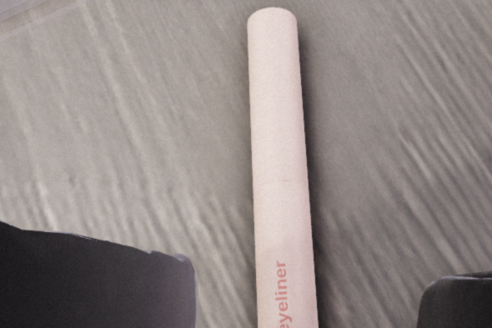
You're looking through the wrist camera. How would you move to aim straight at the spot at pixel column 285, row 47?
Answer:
Left by 0.002 meters and up by 0.010 meters
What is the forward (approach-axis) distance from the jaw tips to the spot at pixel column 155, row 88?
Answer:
About 0.068 meters
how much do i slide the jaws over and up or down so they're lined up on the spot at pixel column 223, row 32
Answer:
Left by 0.018 meters and up by 0.009 meters
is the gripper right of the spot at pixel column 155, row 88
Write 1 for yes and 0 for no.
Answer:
1
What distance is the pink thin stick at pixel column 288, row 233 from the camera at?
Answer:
About 0.114 meters
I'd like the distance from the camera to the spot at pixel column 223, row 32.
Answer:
About 0.144 meters
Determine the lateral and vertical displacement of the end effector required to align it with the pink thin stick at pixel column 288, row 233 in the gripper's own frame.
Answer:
Left by 0.002 meters and down by 0.018 meters
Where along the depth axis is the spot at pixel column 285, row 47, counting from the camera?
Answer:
About 0.130 meters
